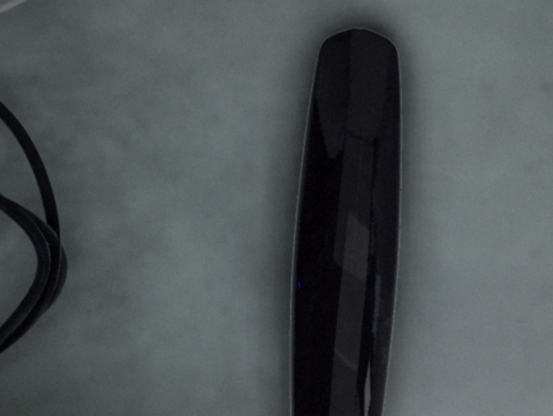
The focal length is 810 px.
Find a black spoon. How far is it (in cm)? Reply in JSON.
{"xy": [344, 90], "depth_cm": 12.5}
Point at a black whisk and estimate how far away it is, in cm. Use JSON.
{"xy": [46, 290], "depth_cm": 12.0}
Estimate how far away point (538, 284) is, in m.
0.149
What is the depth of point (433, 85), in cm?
13.1
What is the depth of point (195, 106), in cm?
13.3
